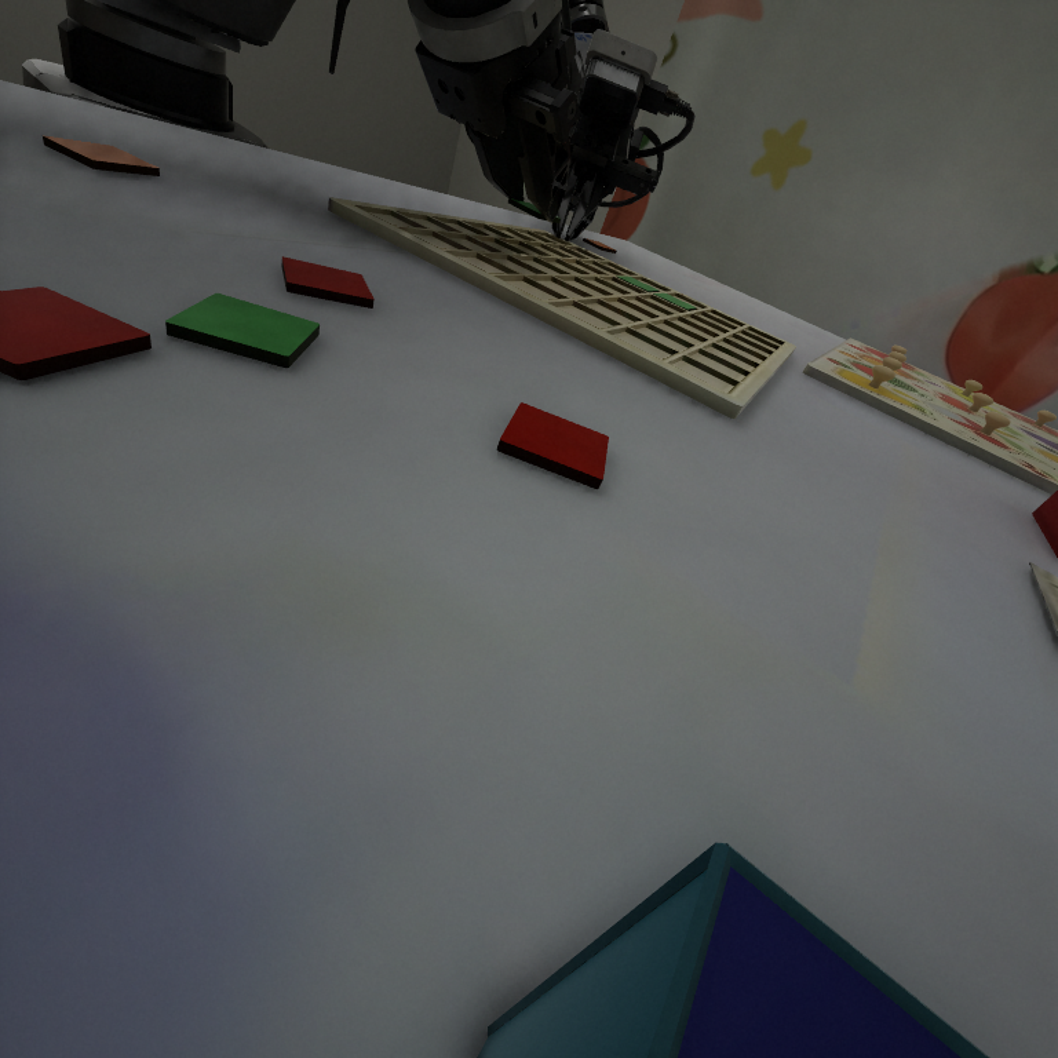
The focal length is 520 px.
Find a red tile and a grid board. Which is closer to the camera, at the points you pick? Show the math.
Red tile: at (558, 449), depth ≈ 11.9 cm
Grid board: at (580, 281), depth ≈ 29.3 cm
Depths: 11.9 < 29.3
Closer to the camera: red tile
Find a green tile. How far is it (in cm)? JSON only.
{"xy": [267, 342], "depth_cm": 11.5}
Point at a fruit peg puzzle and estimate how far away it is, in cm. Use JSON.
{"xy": [959, 436], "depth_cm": 28.5}
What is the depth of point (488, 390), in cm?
14.1
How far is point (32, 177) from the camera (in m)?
0.158
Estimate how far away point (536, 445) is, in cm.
11.7
